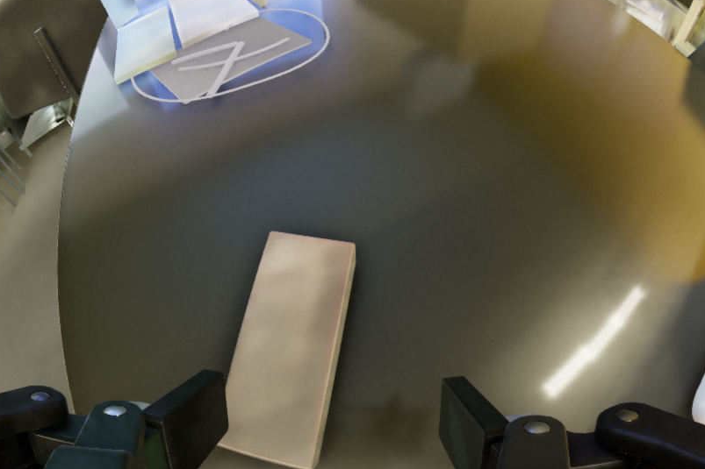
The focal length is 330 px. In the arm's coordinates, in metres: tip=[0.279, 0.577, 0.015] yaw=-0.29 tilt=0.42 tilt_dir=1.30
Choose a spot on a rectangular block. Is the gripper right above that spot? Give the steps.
Rectangular block: at (269, 408)
Where the gripper would land: (343, 402)
Gap right in the picture ≈ -0.035 m
Gap up in the picture ≈ -0.004 m
Picture right, in the arm's axes = (cos(yaw), sin(yaw)) = (cos(-0.29), sin(-0.29)) = (0.958, -0.286)
Picture up, in the arm's axes = (-sin(yaw), cos(yaw)) = (0.286, 0.958)
Move = gap right × picture right + gap up × picture up = -0.035 × (0.958, -0.286) + (-0.004) × (0.286, 0.958) = (-0.035, 0.006) m
Target = tip + move = (0.279, 0.577) + (-0.035, 0.006) = (0.244, 0.583) m
Distance to move = √((-0.035)² + 0.006²) = 0.036 m
Lined up (within 0.02 m)? 0.036 ≥ 0.02, so no
